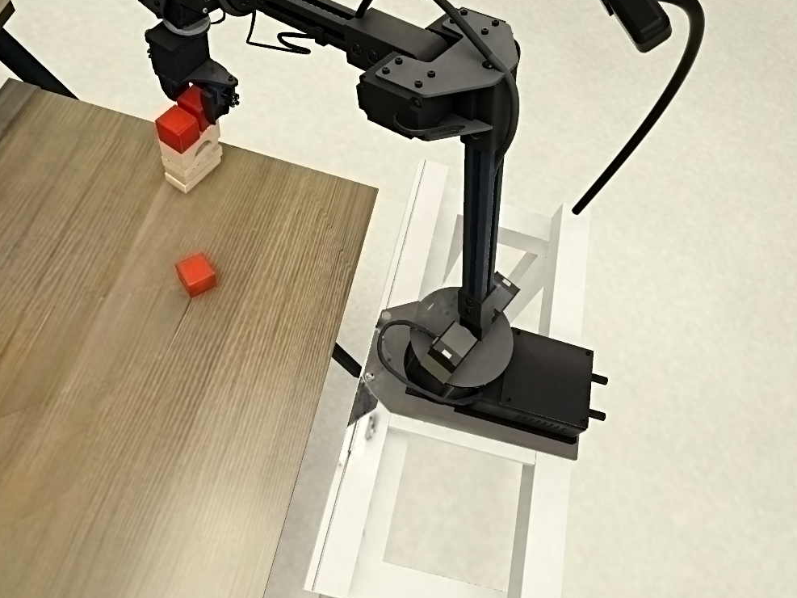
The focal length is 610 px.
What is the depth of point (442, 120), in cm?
36.9
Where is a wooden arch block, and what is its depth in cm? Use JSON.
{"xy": [210, 132], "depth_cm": 65.3}
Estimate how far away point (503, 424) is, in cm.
64.1
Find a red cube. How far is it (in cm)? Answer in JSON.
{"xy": [171, 132], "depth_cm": 59.7}
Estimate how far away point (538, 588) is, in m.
0.580
